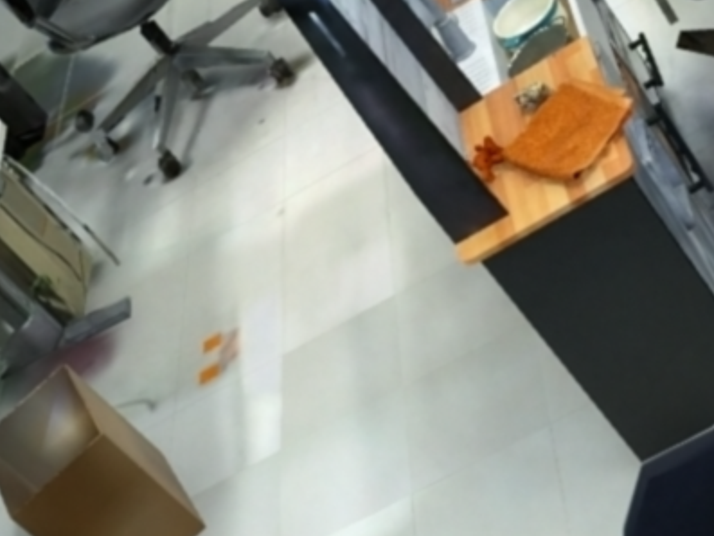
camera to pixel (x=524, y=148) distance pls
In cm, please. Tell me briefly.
Depth: 248 cm.
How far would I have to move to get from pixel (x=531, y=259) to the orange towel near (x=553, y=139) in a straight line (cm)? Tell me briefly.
Best guess: 18 cm.
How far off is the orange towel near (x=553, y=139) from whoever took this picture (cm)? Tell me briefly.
246 cm from the camera.
